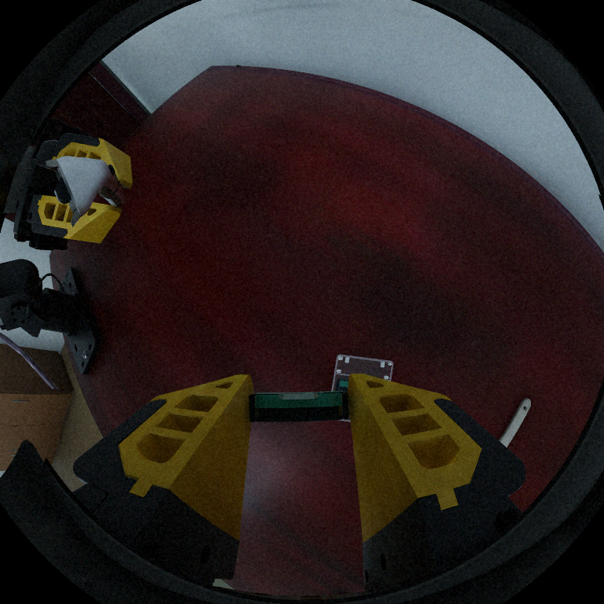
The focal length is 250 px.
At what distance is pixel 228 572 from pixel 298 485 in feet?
0.506

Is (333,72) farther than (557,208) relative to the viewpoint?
Yes

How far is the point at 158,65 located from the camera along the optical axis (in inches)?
18.20

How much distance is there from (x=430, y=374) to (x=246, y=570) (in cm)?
29.7

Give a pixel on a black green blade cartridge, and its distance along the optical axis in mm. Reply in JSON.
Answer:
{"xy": [268, 406], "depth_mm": 88}

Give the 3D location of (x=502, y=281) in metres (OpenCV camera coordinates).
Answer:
(0.178, -0.018, 0.171)

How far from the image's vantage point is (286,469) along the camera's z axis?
181mm

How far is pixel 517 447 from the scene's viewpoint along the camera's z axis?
136mm

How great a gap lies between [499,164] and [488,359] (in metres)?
0.216

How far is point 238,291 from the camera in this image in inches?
8.85

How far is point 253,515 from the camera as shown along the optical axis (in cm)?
17.6

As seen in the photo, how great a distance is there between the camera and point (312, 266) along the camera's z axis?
8.40 inches

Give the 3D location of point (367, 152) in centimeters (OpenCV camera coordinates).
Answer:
(7.0, -15.8, 22.6)

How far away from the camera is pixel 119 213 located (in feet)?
0.405

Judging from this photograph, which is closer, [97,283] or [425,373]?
[425,373]

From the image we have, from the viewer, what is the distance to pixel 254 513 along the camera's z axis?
6.95 inches

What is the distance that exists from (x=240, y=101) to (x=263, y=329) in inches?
14.16

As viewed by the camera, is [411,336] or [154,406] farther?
[411,336]
